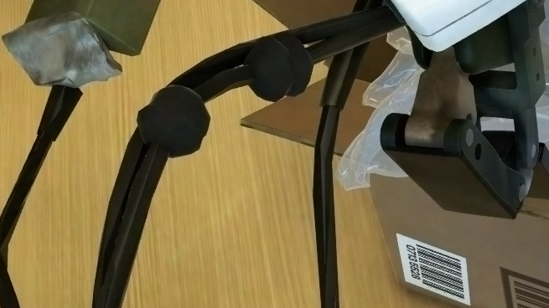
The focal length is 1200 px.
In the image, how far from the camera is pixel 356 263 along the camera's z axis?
903 millimetres

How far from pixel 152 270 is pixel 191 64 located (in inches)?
8.00

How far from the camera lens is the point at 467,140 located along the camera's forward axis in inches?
13.54

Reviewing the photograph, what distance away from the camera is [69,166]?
102.1cm

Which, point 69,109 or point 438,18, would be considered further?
point 69,109

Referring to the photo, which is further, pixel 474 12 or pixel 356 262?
pixel 356 262

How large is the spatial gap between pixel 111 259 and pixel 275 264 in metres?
0.69

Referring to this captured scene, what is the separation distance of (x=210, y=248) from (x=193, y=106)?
70.0cm

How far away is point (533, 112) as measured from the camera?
0.39m

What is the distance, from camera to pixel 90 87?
1064 millimetres

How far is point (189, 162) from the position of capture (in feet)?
3.25

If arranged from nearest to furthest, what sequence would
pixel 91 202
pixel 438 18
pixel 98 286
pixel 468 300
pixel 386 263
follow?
pixel 98 286, pixel 438 18, pixel 468 300, pixel 386 263, pixel 91 202

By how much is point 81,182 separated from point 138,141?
2.527 ft

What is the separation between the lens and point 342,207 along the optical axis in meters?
0.93

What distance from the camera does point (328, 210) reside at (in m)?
0.30

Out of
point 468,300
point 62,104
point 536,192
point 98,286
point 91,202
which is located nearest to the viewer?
point 98,286

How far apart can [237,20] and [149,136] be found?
2.714ft

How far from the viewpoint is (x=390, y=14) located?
0.29m

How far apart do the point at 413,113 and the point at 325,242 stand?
2.83 inches

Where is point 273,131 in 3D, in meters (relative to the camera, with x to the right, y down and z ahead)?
(0.000, -0.011, 0.578)

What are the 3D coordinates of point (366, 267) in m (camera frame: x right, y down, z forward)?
(0.069, 0.085, 0.899)

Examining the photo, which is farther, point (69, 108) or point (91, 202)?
point (91, 202)

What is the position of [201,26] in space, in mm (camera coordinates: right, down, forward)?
(-65, -114, 1071)
